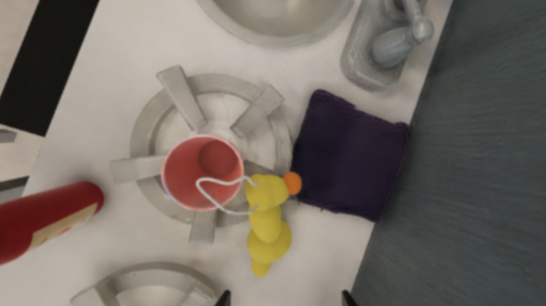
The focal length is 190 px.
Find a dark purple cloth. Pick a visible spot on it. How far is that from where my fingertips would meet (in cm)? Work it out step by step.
Where the fingertips would meet: pixel (286, 301), depth ~ 10.0 cm
Dark purple cloth: pixel (362, 156), depth ~ 18.8 cm
Forward = object depth - fingertip depth = 18.8 - 10.0 = 8.8 cm
Right of the fingertips ~ 7.4 cm
Down from the fingertips ~ -6.7 cm
Straight-line distance = sqrt(forward**2 + right**2 + down**2) = sqrt(8.8**2 + 7.4**2 + (-6.7)**2) = 13.3 cm
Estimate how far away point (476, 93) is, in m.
0.156
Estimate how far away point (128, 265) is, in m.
0.163
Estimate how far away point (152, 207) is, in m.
0.165
